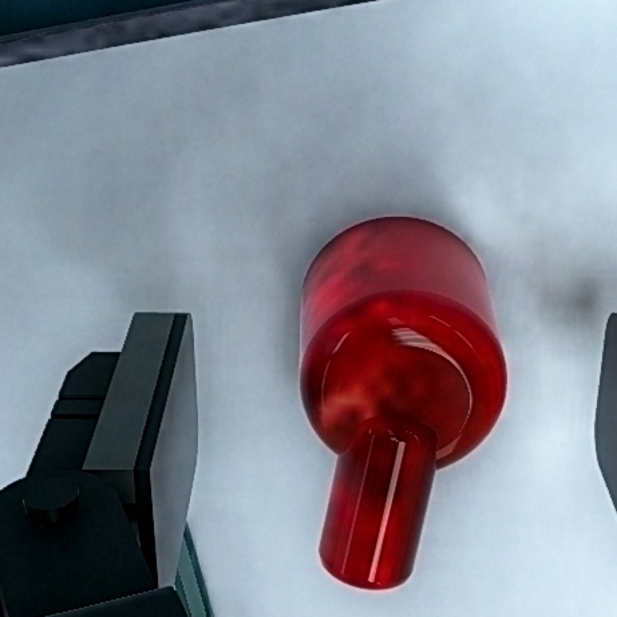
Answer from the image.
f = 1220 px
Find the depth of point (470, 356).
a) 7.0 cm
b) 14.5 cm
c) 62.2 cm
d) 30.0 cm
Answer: b
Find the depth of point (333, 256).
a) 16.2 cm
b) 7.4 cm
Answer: a
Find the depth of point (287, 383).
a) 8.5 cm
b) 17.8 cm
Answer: b
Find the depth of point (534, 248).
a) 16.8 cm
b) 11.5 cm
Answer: a
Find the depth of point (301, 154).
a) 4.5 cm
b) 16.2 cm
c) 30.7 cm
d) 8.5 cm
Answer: b
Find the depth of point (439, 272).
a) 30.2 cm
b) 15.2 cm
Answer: b
